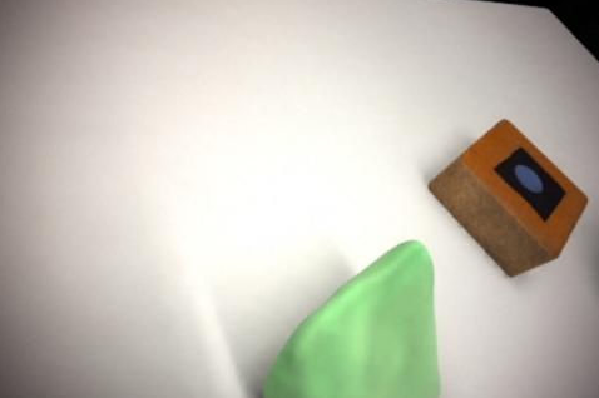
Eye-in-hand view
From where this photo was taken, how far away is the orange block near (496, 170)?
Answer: Roughly 0.262 metres from the viewpoint.
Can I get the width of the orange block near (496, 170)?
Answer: Somewhere near 0.089 metres.
